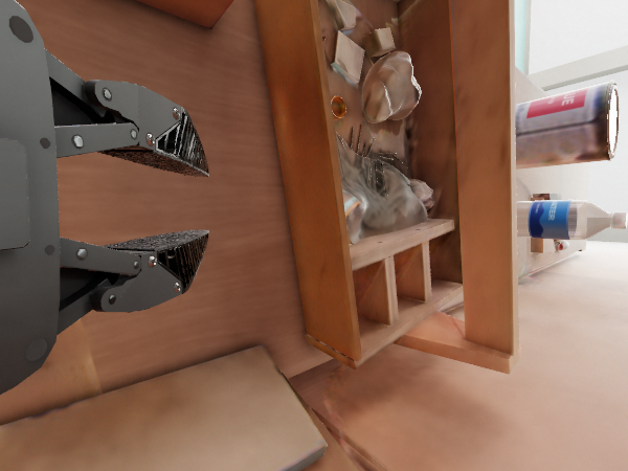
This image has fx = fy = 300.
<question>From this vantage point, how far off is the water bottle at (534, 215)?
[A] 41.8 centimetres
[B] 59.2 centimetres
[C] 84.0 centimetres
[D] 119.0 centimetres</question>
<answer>[B]</answer>
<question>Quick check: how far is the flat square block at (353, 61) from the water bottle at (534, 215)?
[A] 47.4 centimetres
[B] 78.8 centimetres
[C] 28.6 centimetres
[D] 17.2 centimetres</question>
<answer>[A]</answer>
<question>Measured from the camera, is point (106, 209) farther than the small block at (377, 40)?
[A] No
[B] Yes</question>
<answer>[A]</answer>
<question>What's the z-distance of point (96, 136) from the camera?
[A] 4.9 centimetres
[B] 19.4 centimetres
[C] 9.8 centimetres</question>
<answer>[C]</answer>
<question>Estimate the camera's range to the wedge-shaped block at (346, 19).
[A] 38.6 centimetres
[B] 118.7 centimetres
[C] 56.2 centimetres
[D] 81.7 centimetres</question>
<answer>[A]</answer>
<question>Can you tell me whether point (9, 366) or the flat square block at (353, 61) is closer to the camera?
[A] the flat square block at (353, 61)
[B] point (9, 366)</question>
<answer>[B]</answer>
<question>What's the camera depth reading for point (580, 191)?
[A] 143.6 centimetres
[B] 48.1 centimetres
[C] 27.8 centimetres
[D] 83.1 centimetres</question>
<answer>[A]</answer>
